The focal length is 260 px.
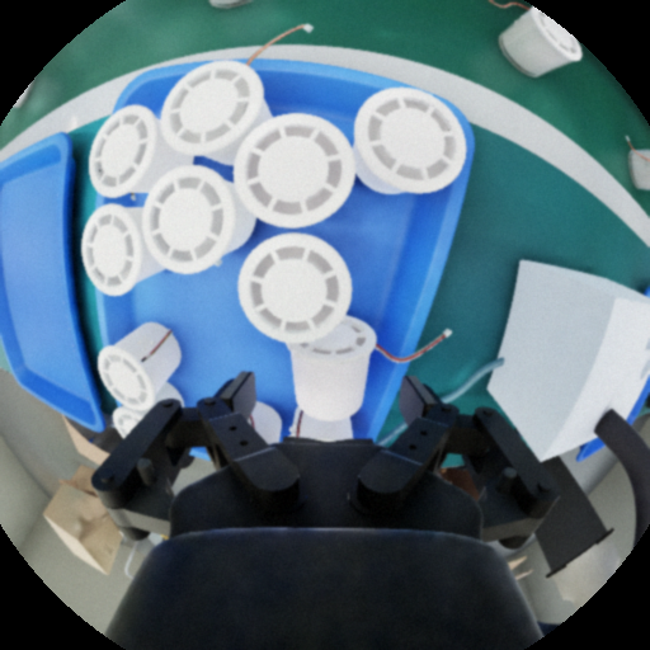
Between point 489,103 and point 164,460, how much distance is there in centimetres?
29.3

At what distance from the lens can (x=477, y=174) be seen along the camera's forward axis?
0.149 metres

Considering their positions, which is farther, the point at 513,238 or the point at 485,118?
the point at 513,238

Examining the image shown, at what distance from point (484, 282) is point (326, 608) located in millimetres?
220

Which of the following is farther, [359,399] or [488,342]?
[488,342]

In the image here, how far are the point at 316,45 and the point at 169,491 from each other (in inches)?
10.64

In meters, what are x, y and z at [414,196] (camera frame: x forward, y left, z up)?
(0.157, -0.061, 0.088)

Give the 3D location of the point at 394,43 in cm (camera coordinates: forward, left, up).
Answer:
(11.3, -5.3, 21.6)

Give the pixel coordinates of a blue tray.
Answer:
(59, 349)

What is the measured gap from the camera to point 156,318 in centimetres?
19.2

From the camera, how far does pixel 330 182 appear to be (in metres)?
0.116

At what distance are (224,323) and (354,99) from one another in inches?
7.20

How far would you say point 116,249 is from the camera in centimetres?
11.5

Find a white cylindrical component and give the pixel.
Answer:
(340, 387)

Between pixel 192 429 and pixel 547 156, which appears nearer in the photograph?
pixel 192 429

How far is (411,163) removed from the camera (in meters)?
0.102

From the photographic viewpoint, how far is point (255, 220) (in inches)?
6.37

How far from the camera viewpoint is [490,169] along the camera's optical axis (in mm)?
147

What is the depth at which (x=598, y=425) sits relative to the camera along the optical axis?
11.8cm
